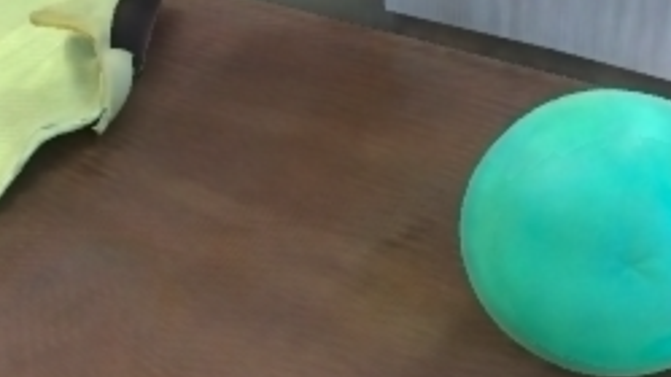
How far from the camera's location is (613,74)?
21.7cm

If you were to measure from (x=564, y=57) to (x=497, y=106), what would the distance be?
0.024m

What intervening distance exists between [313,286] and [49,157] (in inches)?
3.48

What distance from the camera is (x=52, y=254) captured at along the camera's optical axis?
19.4 cm

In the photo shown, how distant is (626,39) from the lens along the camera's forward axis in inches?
8.24

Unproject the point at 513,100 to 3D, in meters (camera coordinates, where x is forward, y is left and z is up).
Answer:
(0.215, -0.039, 0.019)

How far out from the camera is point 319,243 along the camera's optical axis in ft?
0.600

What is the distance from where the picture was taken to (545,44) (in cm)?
22.5

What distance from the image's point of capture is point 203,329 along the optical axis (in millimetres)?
167

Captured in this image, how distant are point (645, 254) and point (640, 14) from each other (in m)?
0.098

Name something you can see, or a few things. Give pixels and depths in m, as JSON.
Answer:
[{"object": "green toy", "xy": [556, 257], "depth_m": 0.123}]

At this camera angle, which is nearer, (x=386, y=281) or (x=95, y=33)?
(x=386, y=281)

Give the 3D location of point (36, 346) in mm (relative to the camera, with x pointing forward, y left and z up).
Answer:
(171, 54, -28)

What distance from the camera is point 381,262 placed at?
0.574ft

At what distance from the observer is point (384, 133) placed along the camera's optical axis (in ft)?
0.697
